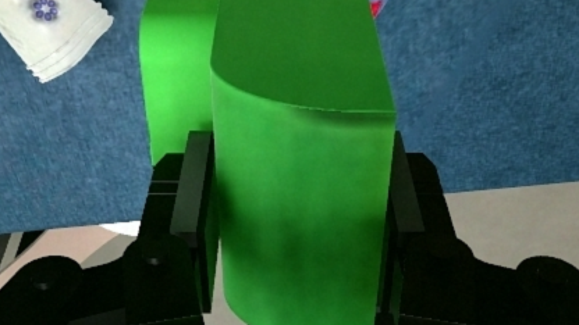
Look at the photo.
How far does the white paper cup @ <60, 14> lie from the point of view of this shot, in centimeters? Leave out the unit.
50.7
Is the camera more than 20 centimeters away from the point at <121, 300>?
no
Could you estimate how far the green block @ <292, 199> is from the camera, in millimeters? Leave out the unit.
146
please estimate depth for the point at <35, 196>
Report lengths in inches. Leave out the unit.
26.2
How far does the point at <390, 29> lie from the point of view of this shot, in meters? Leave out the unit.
0.592
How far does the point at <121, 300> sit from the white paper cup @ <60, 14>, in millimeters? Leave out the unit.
414
